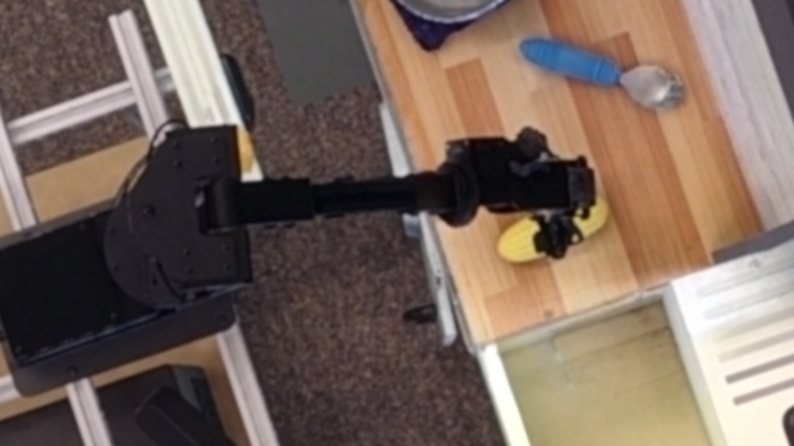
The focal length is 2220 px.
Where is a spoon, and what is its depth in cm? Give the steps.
Position in the image: (649, 87)
Edges: (520, 52), (682, 94)
Size in the image = √((682 − 520)² + (94 − 52)²) = 167 px
Real size ≈ 13.1 cm
Depth = focal length × real size / size in the image = 2220 × 13.1 / 167 = 174.1 cm
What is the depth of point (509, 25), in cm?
176.7
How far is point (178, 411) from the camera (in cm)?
141.7
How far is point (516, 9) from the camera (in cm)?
176.6
